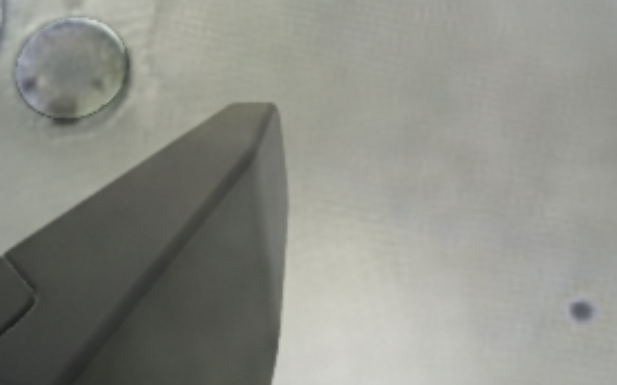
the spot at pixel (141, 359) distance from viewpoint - 7.3 cm
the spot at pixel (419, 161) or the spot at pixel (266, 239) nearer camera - The spot at pixel (266, 239)
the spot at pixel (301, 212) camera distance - 25.1 cm
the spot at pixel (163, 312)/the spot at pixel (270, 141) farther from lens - The spot at pixel (270, 141)
